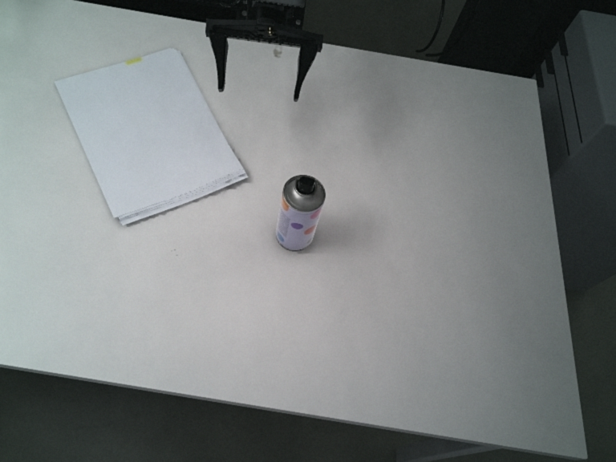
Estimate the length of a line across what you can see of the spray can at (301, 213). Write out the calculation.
Actual size ≈ 5.8 cm
Opposite edges: (279, 209), (319, 217)
Apparent size = √((319 − 279)² + (217 − 209)²) = 41 px
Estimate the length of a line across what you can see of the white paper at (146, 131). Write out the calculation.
Actual size ≈ 21.9 cm
Opposite edges: (87, 157), (206, 105)
Apparent size = √((206 − 87)² + (157 − 105)²) = 130 px
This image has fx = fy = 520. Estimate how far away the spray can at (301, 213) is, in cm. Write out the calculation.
Distance = focal length × actual size ÷ apparent size = 520 × 5.8 ÷ 41 = 73.6 cm
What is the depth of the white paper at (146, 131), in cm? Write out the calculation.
Distance = focal length × actual size ÷ apparent size = 520 × 21.9 ÷ 130 = 87.6 cm
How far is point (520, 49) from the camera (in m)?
1.297
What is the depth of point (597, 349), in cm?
163.7
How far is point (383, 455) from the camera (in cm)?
141.6
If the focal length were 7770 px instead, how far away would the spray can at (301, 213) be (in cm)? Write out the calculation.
Distance = focal length × actual size ÷ apparent size = 7770 × 5.8 ÷ 41 = 1099.2 cm
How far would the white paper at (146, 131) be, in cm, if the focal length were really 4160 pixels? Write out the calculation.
Distance = focal length × actual size ÷ apparent size = 4160 × 21.9 ÷ 130 = 700.8 cm
